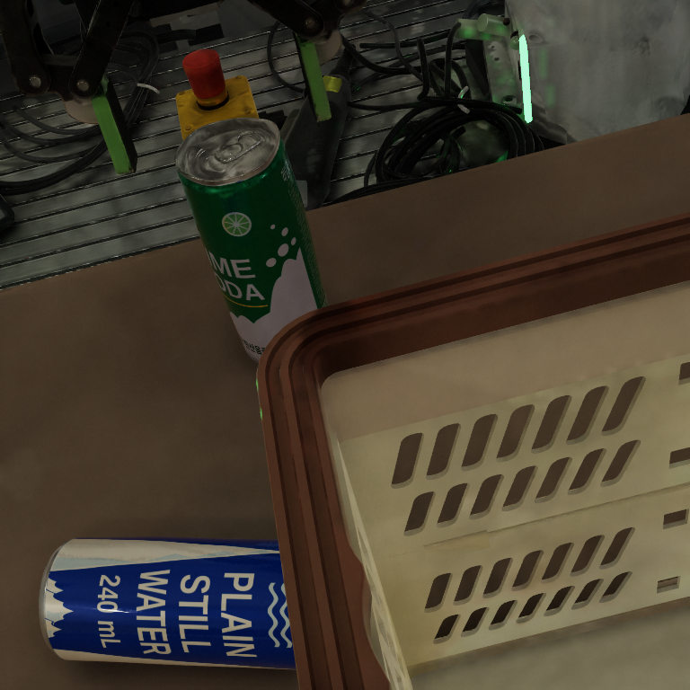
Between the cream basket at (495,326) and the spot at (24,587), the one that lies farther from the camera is the spot at (24,587).
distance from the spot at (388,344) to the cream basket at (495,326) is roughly 3 cm
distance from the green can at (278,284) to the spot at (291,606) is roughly 29 cm
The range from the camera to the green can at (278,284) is 47 cm.
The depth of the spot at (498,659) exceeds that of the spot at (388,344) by 14 cm.
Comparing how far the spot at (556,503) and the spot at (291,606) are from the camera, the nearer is the spot at (291,606).
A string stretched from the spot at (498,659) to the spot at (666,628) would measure 7 cm.
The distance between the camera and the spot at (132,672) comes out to 42 cm.
